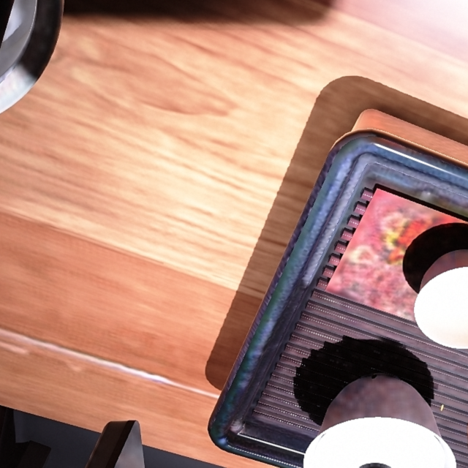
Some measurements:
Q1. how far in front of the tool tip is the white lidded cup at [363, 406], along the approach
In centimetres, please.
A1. 19.1 centimetres.

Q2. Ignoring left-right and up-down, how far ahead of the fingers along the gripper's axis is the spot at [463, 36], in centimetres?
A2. 23.0 centimetres.

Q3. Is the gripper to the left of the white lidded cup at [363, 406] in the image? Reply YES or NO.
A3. YES.

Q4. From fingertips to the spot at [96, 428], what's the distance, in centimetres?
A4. 44.3 centimetres.

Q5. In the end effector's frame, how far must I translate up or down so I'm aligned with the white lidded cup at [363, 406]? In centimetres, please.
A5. Down by 12.4 centimetres.

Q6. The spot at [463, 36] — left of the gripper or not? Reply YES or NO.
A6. NO.

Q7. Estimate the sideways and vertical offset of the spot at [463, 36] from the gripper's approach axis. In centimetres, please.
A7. Right by 7.4 centimetres / up by 7.7 centimetres.

